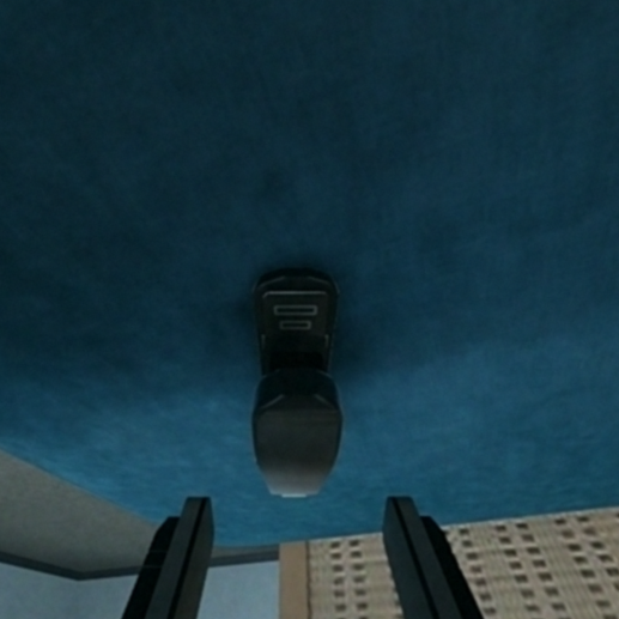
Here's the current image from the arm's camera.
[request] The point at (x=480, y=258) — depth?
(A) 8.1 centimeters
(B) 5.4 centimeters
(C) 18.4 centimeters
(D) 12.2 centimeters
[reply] (D)
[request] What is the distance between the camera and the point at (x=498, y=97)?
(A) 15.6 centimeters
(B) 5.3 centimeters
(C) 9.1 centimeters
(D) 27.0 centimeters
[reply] (C)
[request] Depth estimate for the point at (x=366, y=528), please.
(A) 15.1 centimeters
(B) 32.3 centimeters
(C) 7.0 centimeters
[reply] (B)
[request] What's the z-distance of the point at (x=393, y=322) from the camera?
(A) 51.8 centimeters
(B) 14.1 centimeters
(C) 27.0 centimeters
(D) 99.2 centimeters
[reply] (B)
